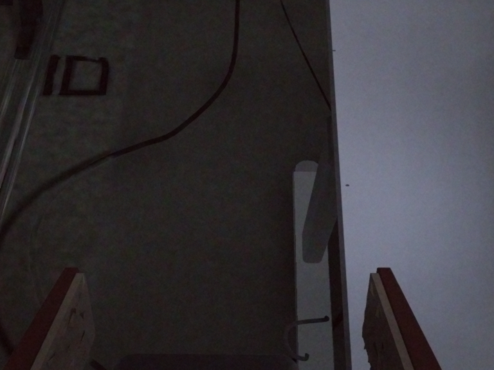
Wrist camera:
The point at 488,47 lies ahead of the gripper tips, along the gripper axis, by 31.7 cm.
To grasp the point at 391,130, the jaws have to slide right.
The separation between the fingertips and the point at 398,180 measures 25.5 cm.
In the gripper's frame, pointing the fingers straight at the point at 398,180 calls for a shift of 11.3 cm to the right and 7.2 cm down.
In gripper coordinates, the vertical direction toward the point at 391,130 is down.
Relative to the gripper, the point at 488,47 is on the right.
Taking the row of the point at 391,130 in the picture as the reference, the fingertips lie below it.
